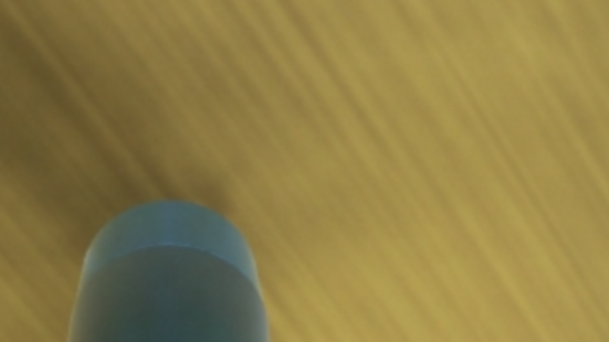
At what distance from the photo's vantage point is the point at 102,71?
0.225m

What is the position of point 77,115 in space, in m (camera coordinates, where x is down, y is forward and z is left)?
(-0.011, 0.228, 0.044)

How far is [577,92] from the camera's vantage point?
0.788 feet

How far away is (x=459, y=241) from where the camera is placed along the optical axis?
0.822 ft

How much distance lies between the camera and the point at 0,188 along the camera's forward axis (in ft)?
0.761

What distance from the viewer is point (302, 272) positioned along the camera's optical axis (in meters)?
0.249

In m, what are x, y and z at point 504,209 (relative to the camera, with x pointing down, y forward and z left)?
(0.008, 0.249, -0.041)

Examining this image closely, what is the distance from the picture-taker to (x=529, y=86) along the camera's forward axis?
0.782 ft

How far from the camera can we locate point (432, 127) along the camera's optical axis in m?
0.239

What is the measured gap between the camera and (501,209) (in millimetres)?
249

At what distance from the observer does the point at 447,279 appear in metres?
0.254

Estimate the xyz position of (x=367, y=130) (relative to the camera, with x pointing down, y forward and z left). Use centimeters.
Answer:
(-0.8, 23.8, -1.2)
